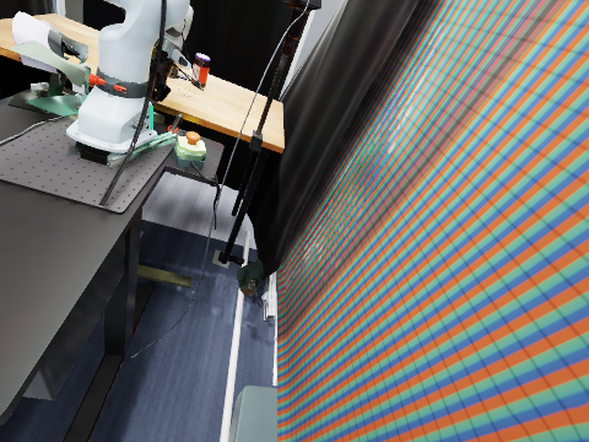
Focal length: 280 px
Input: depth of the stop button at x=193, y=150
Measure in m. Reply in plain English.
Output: Close to 0.802m.
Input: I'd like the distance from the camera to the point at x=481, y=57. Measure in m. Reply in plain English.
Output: It's 0.664m away.
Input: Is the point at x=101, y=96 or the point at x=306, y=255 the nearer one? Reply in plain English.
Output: The point at x=101, y=96 is closer to the camera.
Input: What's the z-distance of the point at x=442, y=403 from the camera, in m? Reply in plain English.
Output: The point at x=442, y=403 sits about 0.518m away.
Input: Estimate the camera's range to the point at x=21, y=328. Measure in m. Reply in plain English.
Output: It's about 0.386m away.
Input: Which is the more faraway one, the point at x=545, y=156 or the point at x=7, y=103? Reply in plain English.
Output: Probably the point at x=7, y=103.
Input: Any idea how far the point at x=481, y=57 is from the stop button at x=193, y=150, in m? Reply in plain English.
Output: The distance is about 0.756m.
